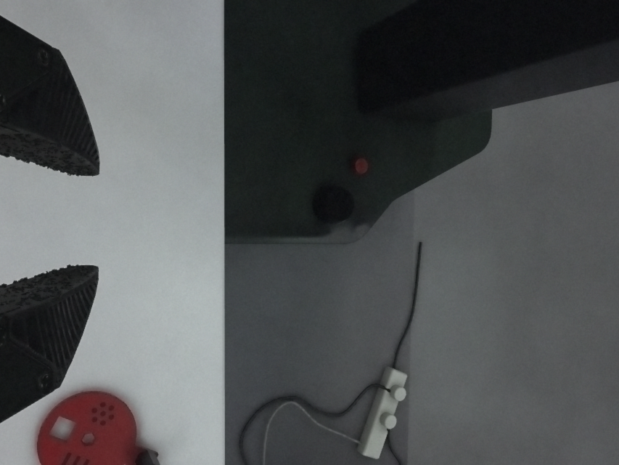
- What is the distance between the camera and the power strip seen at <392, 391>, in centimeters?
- Somewhere near 133.3 centimeters.
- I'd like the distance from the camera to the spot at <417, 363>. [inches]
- Looks like 56.2 inches.
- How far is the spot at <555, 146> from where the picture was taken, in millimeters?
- It's 1626 millimeters away.
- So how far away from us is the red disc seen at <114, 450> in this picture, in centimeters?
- Roughly 33.7 centimeters from the viewpoint.
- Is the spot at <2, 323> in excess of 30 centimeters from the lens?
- Nope.
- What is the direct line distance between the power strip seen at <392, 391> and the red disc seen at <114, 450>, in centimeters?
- I get 107.8 centimeters.
